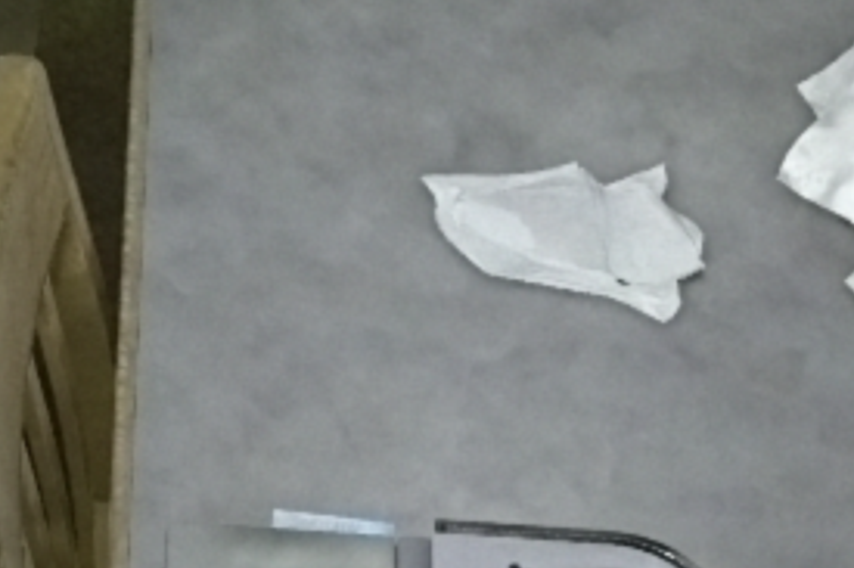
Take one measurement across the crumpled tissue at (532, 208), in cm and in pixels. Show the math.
Physical size ≈ 17.7 cm
Endpoints: (422, 178), (701, 254)
Apparent size = sqrt((701 - 422)^2 + (254 - 178)^2) = 289 px
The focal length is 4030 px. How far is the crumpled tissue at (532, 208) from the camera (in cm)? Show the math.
Distance from the camera = focal length * physical size / apparent size = 4030 * 17.7 / 289 = 246.8 cm
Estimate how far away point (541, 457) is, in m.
2.34
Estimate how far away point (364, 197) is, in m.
2.47
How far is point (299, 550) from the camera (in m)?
1.91
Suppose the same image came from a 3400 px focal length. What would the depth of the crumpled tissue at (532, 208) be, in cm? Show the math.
Distance from the camera = focal length * physical size / apparent size = 3400 * 17.7 / 289 = 208.2 cm
